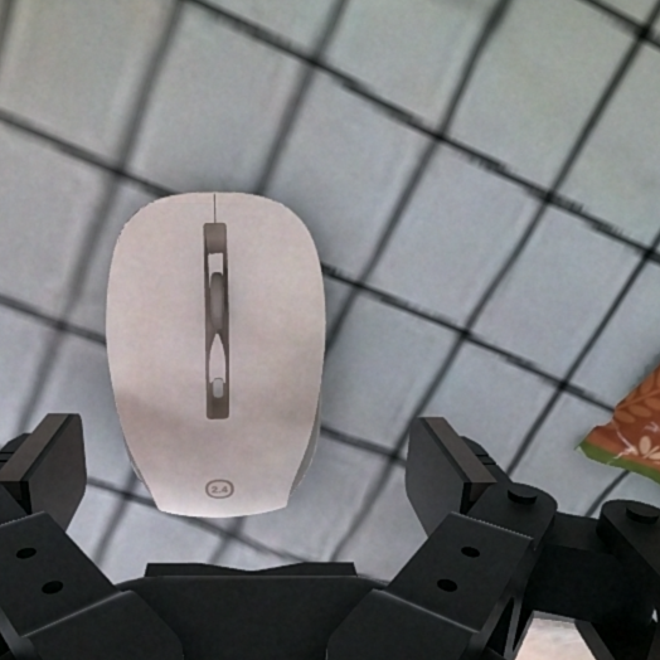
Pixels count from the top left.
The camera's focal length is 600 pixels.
Q1. How much should the claw move across and up or down to aim at pixel (179, 205) in cm?
A1. left: 1.7, up: 5.7

Q2. What lateral correction lines the TCP up with the white mouse near (176, 373) in cm?
A2. left: 1.8

Q3. how far in front of the tool tip is the white mouse near (176, 373), along the approach
(in cm) Leave out the unit.
A3. 0.9

Q4. Pixel (323, 329) — how far ahead of the fingertips along the approach axis in cm? Leave out the unit.
A4. 2.0

Q5. To grab pixel (323, 329), do I steer left or right?
A5. right

Q6. Fingertips to pixel (233, 312): how far in cm? Leave out the unit.
A6. 3.4

Q7. Tell me whether the white mouse near (176, 373) is above or below the gripper axis in the wrist view, and how far. (in cm)
A7. up: 1.6

